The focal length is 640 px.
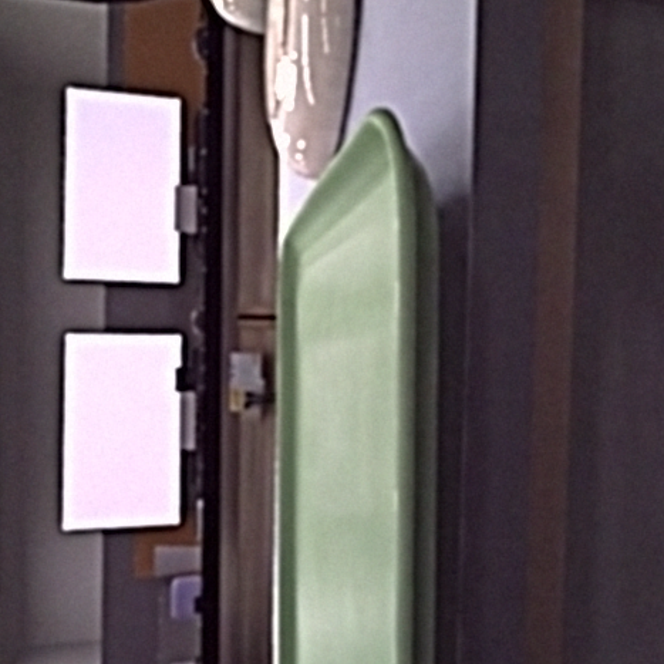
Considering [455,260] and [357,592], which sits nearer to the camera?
[455,260]

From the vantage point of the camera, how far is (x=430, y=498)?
13.0 cm

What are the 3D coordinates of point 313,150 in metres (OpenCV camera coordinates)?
(-0.010, -0.101, 0.364)

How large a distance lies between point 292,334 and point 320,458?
10.3 centimetres

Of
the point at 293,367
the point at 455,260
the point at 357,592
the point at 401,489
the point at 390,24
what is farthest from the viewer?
the point at 293,367

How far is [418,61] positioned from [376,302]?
9.6 cm

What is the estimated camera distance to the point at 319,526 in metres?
0.293

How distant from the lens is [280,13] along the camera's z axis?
0.381 metres

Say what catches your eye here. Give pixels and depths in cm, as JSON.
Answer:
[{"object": "white plate", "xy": [310, 128], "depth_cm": 35.2}, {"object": "green tray", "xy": [346, 472], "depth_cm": 22.9}]

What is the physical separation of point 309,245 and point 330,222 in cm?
6.6

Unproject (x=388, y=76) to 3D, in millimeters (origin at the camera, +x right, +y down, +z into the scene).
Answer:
(23, -103, 263)

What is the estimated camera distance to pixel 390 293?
6.65 inches

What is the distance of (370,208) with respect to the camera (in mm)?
191

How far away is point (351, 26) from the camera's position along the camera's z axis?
31.5 cm

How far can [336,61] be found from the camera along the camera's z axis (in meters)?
0.323

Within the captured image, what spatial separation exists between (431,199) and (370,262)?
6.0cm

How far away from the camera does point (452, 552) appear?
18.5 cm

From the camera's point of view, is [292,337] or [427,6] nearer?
[427,6]
